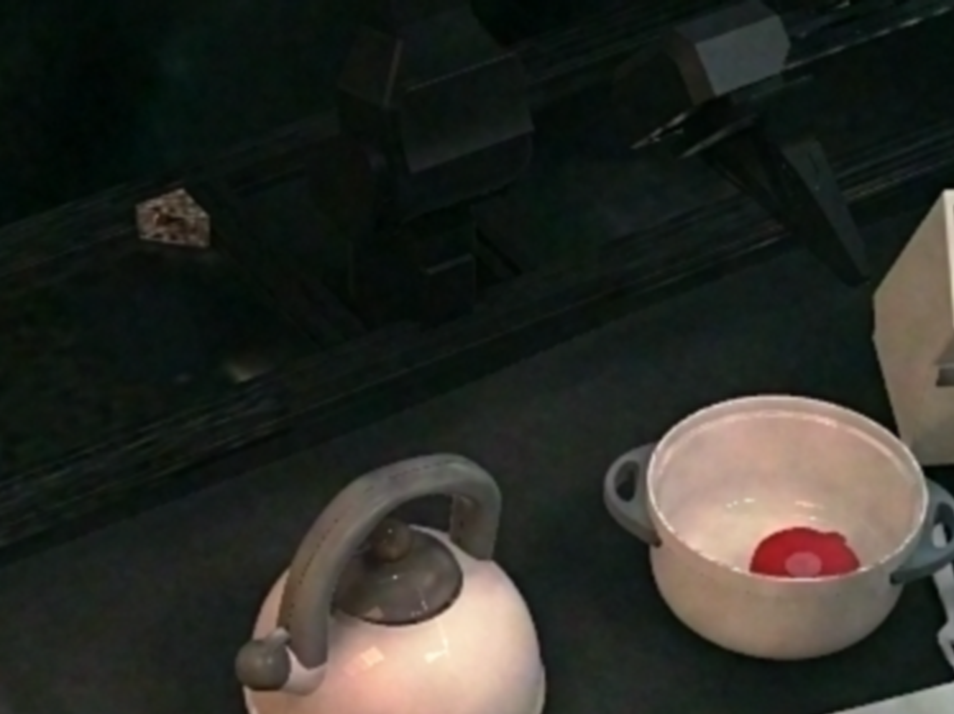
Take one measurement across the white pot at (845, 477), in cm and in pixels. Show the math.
Real span ~ 12.3 cm
Edges: (662, 597), (904, 445)
Apparent span = sqrt((904 - 662)**2 + (597 - 445)**2) = 286 px
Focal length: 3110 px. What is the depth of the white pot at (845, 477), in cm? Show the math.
Distance from the camera = focal length * real span / apparent span = 3110 * 12.3 / 286 = 133.8 cm
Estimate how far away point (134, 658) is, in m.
1.333
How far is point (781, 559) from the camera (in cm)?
132.2
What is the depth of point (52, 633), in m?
1.346
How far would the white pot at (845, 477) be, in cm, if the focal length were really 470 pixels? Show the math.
Distance from the camera = focal length * real span / apparent span = 470 * 12.3 / 286 = 20.2 cm
